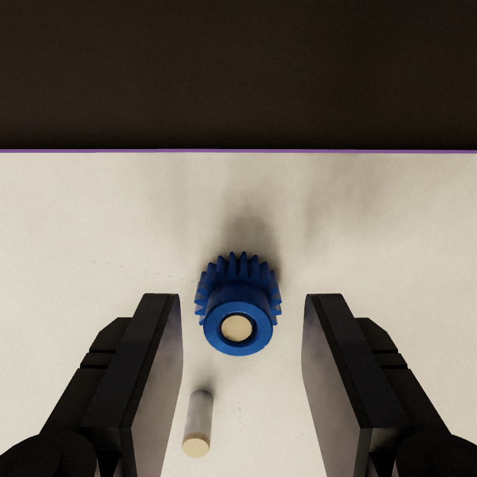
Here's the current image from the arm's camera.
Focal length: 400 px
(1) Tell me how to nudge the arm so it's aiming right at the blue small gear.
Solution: 2 mm to the right, 6 mm up
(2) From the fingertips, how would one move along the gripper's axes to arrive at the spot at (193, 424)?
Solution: 13 mm to the left, 36 mm down, 15 mm forward
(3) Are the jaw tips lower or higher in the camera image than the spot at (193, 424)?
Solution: higher
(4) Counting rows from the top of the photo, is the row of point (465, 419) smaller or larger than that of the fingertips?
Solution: larger
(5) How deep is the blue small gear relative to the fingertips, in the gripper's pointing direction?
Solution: about 10 mm
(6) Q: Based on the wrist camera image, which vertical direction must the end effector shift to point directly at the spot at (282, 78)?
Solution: up
